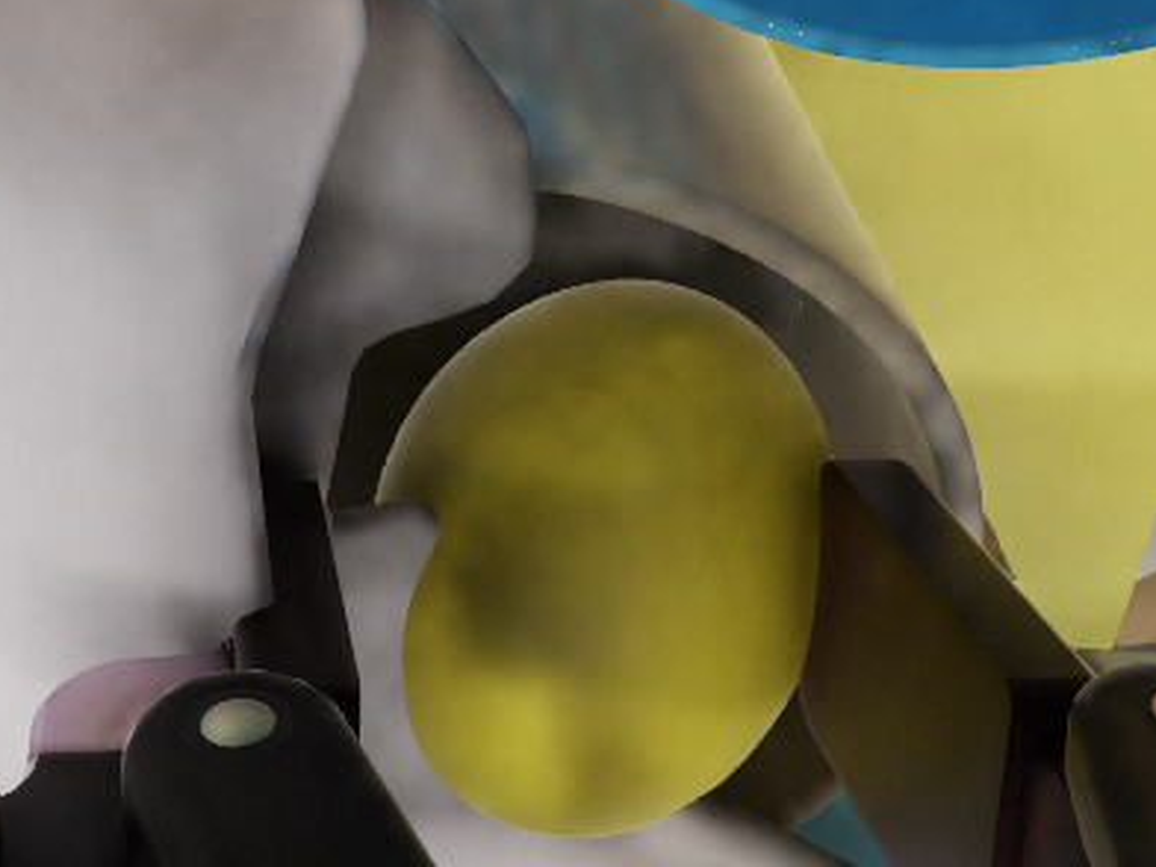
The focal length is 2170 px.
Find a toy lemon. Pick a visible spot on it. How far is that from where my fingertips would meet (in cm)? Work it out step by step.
Where the fingertips would meet: pixel (556, 567), depth: about 16.6 cm
Toy lemon: pixel (626, 659), depth: about 15.6 cm
Forward = object depth - fingertip depth = 15.6 - 16.6 = -1.0 cm
Right of the fingertips: about 0.4 cm
Down from the fingertips: about 0.5 cm
Total distance = sqrt(forward^2 + right^2 + down^2) = sqrt((-1.0)^2 + 0.4^2 + 0.5^2) = 1.2 cm
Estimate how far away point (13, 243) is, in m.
0.13
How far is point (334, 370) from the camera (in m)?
0.14
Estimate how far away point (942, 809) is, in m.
0.14
